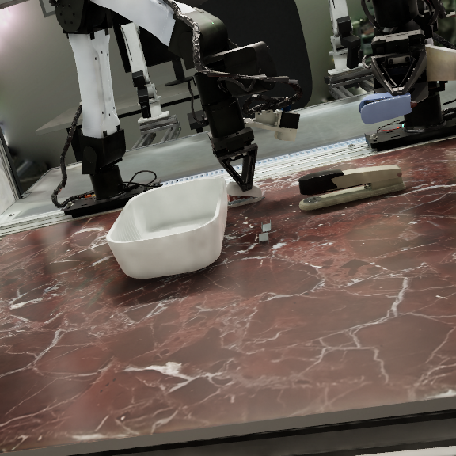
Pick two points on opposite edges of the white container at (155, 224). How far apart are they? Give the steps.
True size ≈ 17.7 cm
Opposite edges: (107, 242), (226, 218)
Apparent size = √((226 - 107)² + (242 - 218)²) = 121 px
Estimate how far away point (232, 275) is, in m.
0.779
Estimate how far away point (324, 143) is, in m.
1.247
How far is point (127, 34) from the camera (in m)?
1.822
